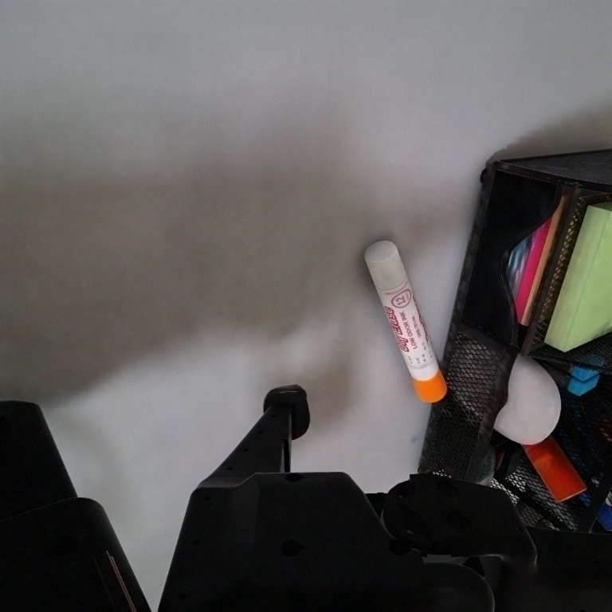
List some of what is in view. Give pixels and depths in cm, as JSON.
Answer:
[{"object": "orange capped white marker", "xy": [425, 365], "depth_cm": 27.2}, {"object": "black mesh organizer", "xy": [531, 198], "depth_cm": 24.2}]

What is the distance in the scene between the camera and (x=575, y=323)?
0.25 meters

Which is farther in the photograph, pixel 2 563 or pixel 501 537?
pixel 501 537

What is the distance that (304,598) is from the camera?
0.09 m

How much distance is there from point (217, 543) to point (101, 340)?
96 mm

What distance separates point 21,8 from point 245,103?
0.226 ft

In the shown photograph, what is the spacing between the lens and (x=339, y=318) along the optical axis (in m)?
0.24

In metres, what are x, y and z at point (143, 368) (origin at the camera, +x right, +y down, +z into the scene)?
(-0.062, 0.024, 0.190)

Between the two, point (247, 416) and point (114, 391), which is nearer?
point (114, 391)

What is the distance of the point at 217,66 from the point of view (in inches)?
6.35

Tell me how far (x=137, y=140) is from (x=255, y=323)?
0.290 feet

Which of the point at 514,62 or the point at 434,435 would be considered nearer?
the point at 514,62

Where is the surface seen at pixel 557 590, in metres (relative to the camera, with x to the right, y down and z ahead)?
(0.054, 0.061, 0.107)

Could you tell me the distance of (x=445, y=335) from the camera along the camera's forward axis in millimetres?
303

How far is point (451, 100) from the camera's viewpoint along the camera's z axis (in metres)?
0.23

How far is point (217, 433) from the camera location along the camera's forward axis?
226 mm

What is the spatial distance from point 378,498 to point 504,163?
0.19 metres

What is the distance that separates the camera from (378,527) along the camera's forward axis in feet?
0.33
